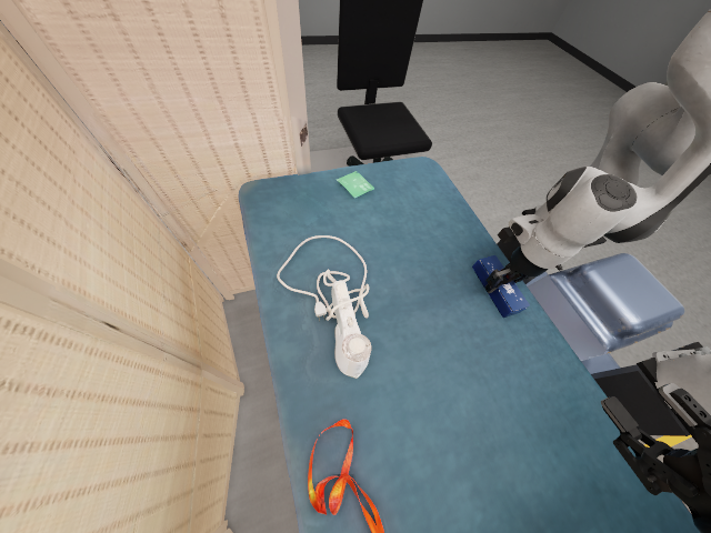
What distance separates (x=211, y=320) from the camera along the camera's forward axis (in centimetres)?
107.4

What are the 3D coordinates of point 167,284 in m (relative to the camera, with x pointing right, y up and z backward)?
(-0.552, -0.054, -0.786)

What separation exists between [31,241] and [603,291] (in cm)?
121.3

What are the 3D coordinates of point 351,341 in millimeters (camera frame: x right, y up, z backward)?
(-7, -143, -512)

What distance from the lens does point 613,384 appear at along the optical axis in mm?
711

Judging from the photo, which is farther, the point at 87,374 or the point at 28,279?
the point at 87,374

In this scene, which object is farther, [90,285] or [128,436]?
[128,436]

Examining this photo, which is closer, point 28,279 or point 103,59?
point 28,279

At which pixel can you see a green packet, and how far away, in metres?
(353,185), 0.875 metres

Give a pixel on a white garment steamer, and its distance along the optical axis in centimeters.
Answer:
(353, 347), 50.6 centimeters

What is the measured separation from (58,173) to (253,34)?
1.551 feet

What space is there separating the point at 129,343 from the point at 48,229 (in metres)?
0.24

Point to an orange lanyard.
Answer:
(333, 503)

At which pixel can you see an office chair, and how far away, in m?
[366,26], 1.362 m

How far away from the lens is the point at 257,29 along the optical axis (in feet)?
1.86

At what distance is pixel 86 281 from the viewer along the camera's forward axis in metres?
0.47

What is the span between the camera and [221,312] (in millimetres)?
1293

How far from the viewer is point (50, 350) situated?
379mm

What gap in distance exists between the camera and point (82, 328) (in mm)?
426

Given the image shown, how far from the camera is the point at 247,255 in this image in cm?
116.2

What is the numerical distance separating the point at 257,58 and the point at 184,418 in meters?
0.91
